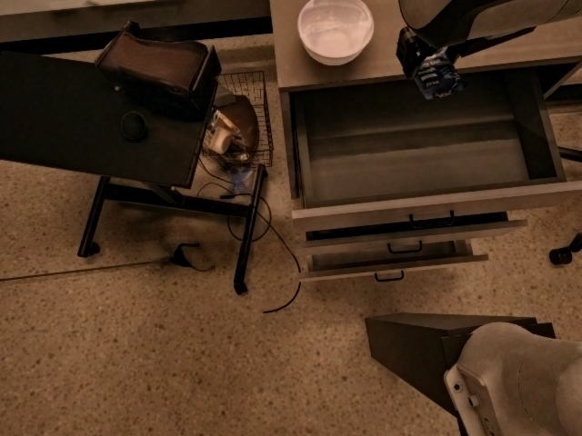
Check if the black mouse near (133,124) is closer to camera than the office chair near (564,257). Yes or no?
Yes
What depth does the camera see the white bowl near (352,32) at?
70.5 cm
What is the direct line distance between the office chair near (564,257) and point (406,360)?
91.5 cm
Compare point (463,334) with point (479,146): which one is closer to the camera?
Point (463,334)
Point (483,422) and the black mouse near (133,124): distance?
92.1 cm
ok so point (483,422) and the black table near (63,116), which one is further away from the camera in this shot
The black table near (63,116)
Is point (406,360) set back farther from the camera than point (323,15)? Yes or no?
Yes
